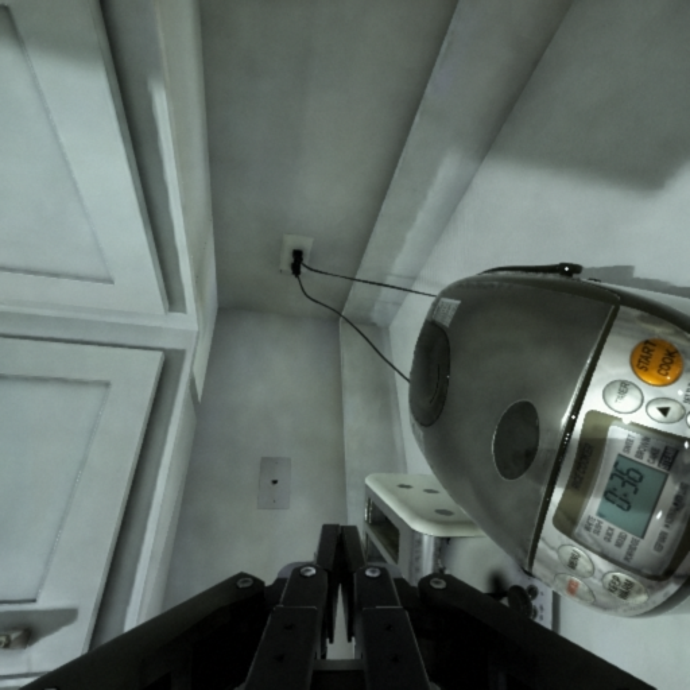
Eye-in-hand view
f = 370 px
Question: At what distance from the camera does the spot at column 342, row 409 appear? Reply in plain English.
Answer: In camera coordinates, the spot at column 342, row 409 has a depth of 99.2 centimeters.

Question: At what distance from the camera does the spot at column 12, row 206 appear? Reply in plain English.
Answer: In camera coordinates, the spot at column 12, row 206 has a depth of 42.5 centimeters.

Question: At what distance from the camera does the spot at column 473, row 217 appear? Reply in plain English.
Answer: In camera coordinates, the spot at column 473, row 217 has a depth of 73.1 centimeters.

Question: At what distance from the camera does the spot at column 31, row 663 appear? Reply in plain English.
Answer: In camera coordinates, the spot at column 31, row 663 has a depth of 37.8 centimeters.

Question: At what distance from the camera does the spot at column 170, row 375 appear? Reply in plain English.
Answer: In camera coordinates, the spot at column 170, row 375 has a depth of 59.9 centimeters.

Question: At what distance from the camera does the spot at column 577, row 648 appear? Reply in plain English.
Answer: In camera coordinates, the spot at column 577, row 648 has a depth of 8.5 centimeters.

